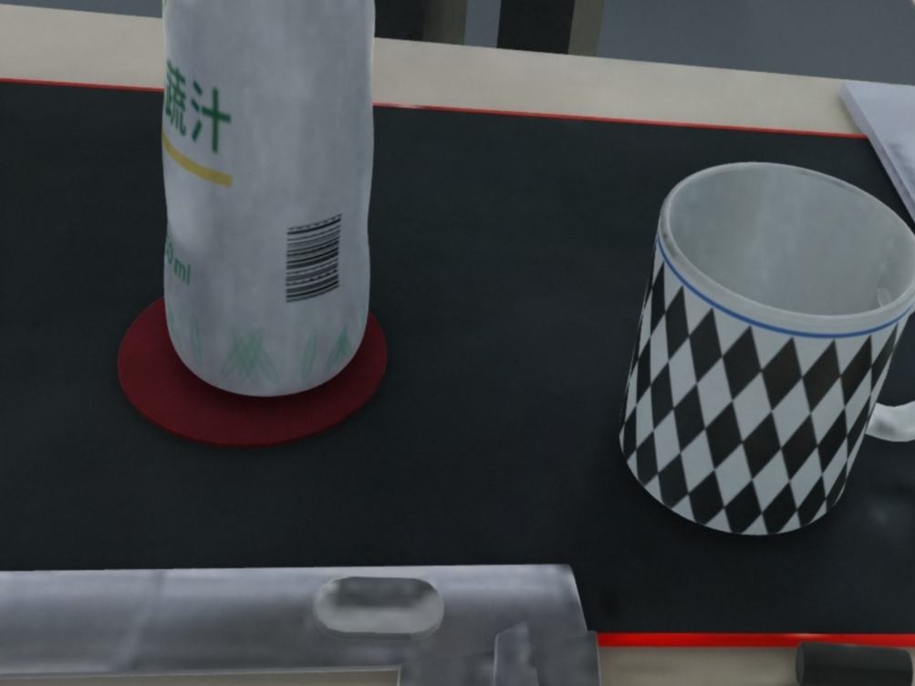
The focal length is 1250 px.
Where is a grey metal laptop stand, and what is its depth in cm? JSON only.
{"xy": [92, 630], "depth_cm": 33.3}
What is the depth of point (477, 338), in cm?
45.1
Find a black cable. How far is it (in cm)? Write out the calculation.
Pixel: (851, 659)
Edge pixels: (795, 664), (913, 672)
Span in the image = √((913 - 795)² + (672 - 664)²) = 118 px
Physical span ≈ 3.2 cm
Distance from the camera = focal length × physical span / span in the image = 1250 × 3.2 / 118 = 33.9 cm
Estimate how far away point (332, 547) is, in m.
0.368
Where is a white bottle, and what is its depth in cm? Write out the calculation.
Pixel: (292, 297)
Edge pixels: (162, 112), (373, 113)
Span in the image = √((373 - 162)² + (113 - 112)²) = 211 px
Physical span ≈ 6.0 cm
Distance from the camera = focal length × physical span / span in the image = 1250 × 6.0 / 211 = 35.5 cm
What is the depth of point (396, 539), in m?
0.374
